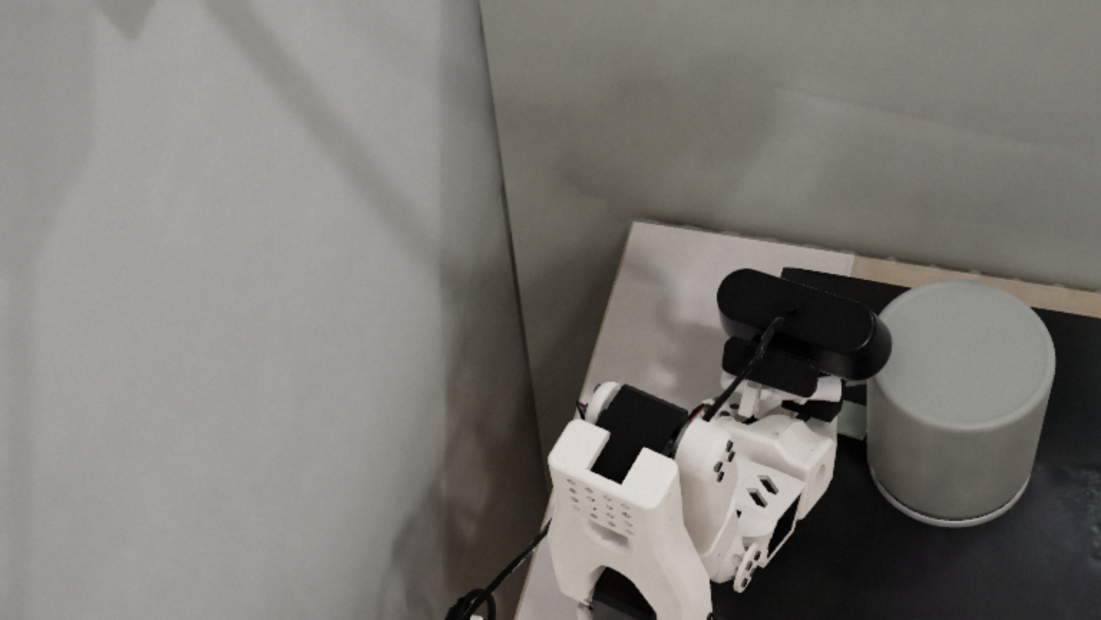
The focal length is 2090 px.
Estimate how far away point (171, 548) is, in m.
0.824
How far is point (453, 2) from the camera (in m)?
1.074
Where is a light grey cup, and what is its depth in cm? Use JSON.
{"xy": [951, 419], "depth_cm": 101.3}
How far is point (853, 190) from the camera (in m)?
1.154
